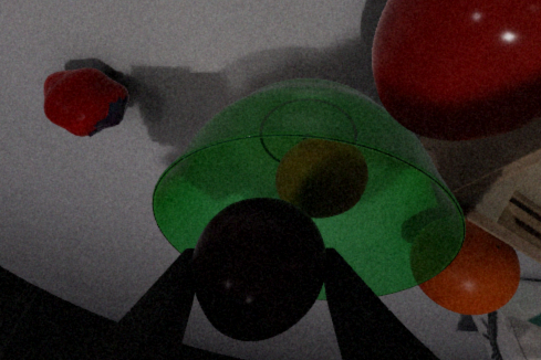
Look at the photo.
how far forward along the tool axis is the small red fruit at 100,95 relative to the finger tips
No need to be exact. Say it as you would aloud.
nine centimetres
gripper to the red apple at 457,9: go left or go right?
right
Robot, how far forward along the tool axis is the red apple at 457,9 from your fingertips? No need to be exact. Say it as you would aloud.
two centimetres
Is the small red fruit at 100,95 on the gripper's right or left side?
left
